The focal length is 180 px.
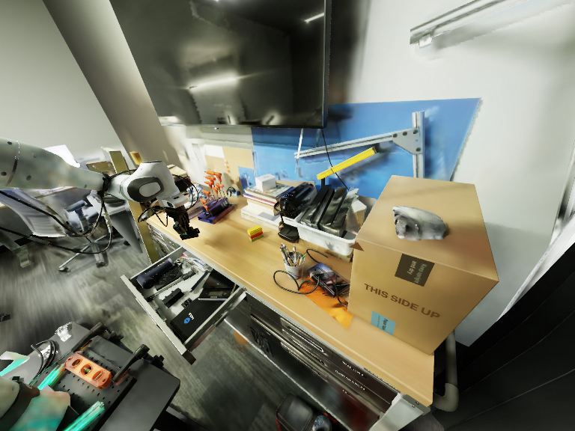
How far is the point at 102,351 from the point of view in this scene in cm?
64.4

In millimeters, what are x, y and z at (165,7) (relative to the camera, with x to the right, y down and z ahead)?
(-710, -1209, 1045)

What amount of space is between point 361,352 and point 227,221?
869 mm

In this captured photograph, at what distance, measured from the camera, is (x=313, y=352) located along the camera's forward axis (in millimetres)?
649

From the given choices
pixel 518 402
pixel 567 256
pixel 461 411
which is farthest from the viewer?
pixel 461 411

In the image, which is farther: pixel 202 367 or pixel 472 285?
pixel 202 367

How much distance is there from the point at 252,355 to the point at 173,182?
1.282 meters

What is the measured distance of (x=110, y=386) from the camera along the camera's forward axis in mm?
549

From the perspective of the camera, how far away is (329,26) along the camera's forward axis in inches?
27.60

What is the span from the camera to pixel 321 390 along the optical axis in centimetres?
82.5

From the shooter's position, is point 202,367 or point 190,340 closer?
point 190,340

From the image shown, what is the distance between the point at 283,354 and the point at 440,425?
0.949 m

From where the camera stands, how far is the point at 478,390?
0.719 metres

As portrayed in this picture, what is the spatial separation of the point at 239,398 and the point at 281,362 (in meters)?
0.430

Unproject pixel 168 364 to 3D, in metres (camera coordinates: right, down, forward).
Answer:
(-0.846, 1.059, 1.285)

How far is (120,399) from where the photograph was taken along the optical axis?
0.528m

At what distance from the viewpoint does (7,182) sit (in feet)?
1.336

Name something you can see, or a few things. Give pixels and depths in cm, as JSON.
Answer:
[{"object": "orange paper", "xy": [323, 303], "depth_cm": 60.1}, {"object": "open drawer", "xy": [174, 255], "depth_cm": 101.8}, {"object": "packaging", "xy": [360, 209], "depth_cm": 72.7}, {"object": "cardboard box", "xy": [411, 261], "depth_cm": 35.6}, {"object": "small white box", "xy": [263, 180], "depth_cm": 92.2}]
